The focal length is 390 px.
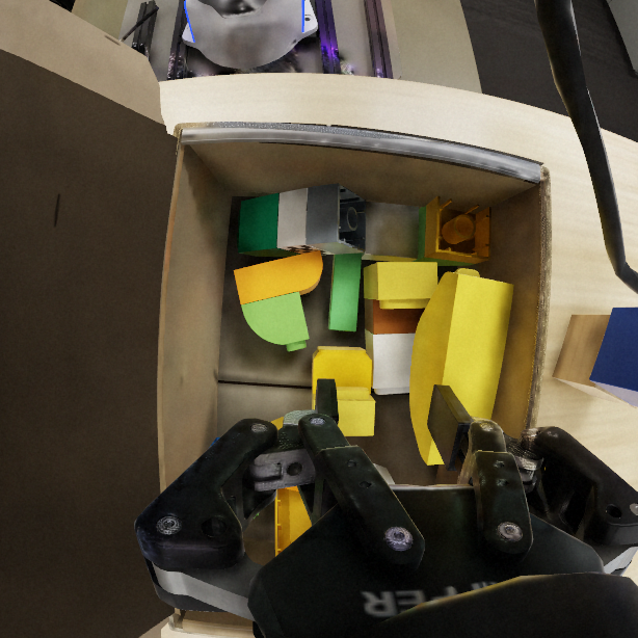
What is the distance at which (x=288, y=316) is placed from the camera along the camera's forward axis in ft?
0.685

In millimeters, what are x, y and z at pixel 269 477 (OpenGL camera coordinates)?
(-16, -50, -116)

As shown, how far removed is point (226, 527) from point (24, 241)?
92 mm

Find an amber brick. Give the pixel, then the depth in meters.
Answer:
(448, 237), 0.203 meters

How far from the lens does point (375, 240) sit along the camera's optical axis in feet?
0.719

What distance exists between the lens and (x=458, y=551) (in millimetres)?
70

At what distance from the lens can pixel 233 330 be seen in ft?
0.787

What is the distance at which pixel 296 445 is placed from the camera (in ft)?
0.383

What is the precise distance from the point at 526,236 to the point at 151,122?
0.164 meters

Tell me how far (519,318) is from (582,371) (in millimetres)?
109

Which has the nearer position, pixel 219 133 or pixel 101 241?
pixel 101 241

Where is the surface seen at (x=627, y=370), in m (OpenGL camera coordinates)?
(0.173, -0.025, -0.170)

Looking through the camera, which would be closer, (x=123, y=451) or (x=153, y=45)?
(x=123, y=451)

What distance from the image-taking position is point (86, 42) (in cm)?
9.2

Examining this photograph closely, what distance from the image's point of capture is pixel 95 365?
4.41 inches

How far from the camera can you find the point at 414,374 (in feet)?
0.662

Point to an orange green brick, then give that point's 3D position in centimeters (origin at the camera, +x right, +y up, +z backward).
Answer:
(270,285), at (-2.6, 1.8, -20.9)

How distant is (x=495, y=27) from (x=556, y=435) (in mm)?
1953

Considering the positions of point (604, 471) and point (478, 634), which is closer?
point (478, 634)
